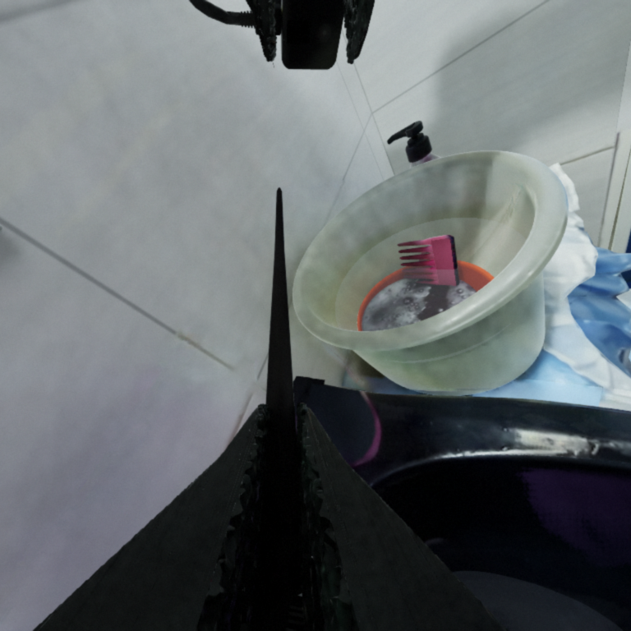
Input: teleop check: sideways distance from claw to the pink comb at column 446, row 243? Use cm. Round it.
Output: right: 17 centimetres
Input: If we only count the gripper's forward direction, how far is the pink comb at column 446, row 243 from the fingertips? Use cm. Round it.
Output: ~20 centimetres
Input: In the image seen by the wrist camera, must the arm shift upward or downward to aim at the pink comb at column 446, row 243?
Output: up
